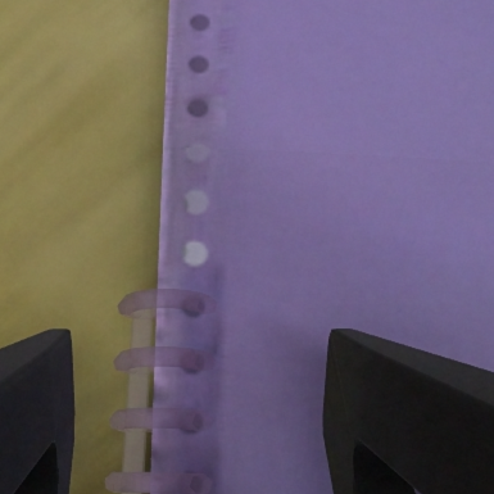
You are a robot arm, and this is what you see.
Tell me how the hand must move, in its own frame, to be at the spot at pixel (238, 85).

Right: 10 mm, up: 24 mm, forward: 66 mm

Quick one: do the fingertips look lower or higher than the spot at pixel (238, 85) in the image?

Lower

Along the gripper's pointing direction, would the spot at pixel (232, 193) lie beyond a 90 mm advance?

No

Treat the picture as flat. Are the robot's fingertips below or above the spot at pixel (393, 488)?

Above

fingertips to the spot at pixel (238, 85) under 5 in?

Yes

